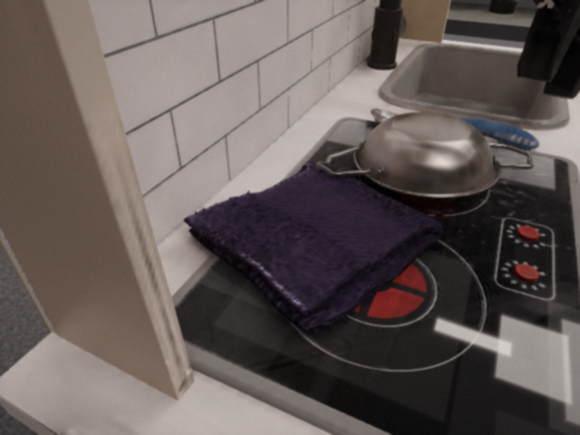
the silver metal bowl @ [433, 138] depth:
263 millimeters
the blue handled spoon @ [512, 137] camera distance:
338 millimeters
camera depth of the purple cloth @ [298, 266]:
210 millimeters
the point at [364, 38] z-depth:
519 millimeters
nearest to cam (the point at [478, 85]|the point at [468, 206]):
The point at [468, 206]
